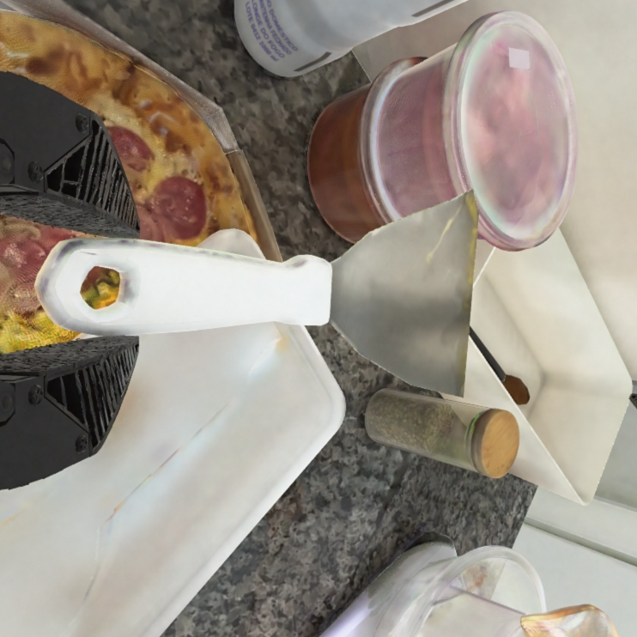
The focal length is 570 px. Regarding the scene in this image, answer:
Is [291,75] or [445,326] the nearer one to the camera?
[445,326]

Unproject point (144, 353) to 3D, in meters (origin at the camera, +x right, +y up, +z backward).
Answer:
(-0.104, -0.021, -0.340)

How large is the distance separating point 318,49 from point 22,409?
34.9 centimetres

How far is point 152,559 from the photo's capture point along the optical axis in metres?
0.35

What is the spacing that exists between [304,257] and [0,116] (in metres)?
0.14

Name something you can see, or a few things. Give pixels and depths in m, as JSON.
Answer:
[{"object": "white handled metal scraper", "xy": [421, 272], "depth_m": 0.302}]

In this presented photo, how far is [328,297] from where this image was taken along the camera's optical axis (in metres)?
0.25

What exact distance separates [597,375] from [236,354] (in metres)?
0.50

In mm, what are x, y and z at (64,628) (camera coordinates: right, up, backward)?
(-142, -173, -318)

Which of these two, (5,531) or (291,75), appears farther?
(291,75)

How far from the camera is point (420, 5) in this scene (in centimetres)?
32.8

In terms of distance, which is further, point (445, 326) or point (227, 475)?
point (227, 475)

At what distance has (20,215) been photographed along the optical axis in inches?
6.07

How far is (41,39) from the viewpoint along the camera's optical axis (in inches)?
12.30

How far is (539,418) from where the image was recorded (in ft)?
2.32

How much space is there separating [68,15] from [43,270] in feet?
0.75

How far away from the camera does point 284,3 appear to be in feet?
1.24

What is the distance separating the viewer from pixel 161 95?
0.36 metres
